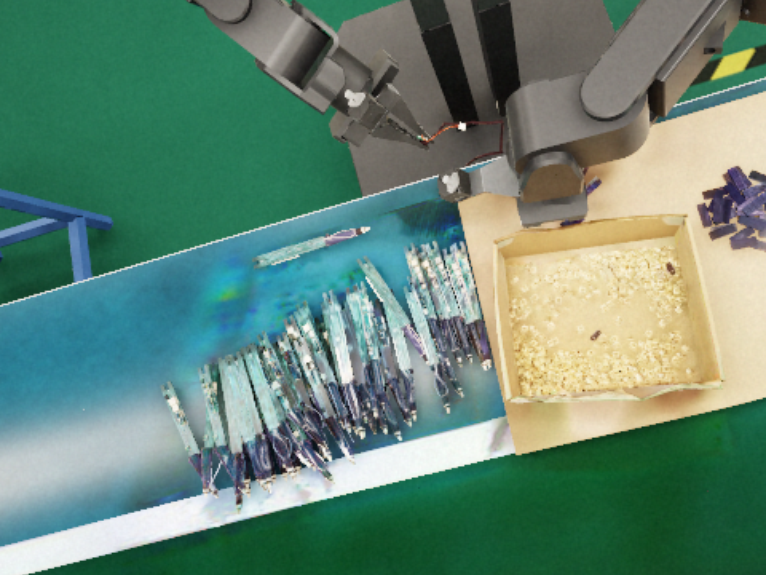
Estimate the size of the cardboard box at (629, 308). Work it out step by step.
True size ~ 21.6 cm
Edge pixels: (496, 326), (708, 298)
Apparent size = sqrt((708 - 496)**2 + (326 - 298)**2) = 214 px
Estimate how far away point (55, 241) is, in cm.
163.4
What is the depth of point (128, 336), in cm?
75.4
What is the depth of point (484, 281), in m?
0.701
